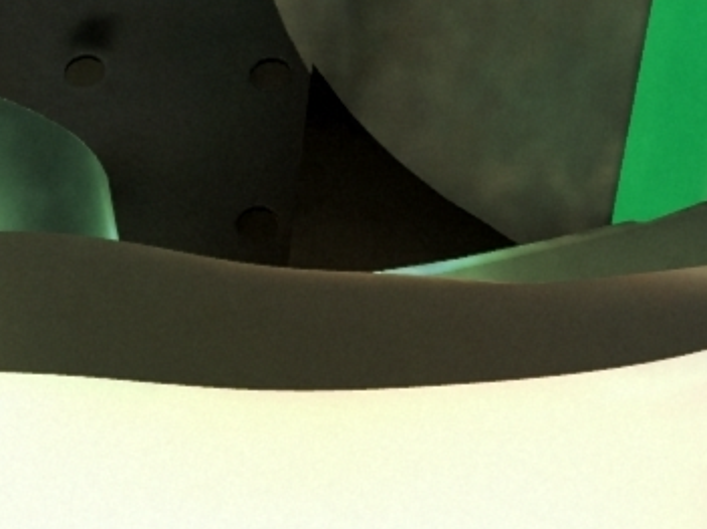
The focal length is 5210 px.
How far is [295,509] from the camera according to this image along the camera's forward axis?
1.324 feet

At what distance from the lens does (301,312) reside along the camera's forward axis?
1.486 ft

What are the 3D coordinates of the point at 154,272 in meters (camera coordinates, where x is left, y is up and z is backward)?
(0.017, -0.001, -0.454)

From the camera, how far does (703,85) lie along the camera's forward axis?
0.599 metres

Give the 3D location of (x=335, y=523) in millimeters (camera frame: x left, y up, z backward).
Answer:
(1, -20, -402)

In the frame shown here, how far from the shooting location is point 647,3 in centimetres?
59.3

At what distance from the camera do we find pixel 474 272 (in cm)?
62.5

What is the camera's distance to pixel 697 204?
0.617 metres

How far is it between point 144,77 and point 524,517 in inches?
12.16

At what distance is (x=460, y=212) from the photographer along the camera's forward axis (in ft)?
2.119

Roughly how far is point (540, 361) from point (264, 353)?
2.7 centimetres

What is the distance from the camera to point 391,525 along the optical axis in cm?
40.3

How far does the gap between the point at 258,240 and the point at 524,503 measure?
0.935 feet

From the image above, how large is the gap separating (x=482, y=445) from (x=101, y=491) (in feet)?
0.126

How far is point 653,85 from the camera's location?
60.1 centimetres

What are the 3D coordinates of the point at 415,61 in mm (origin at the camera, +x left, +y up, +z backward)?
(-8, 25, -640)

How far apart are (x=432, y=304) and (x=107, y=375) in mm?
35
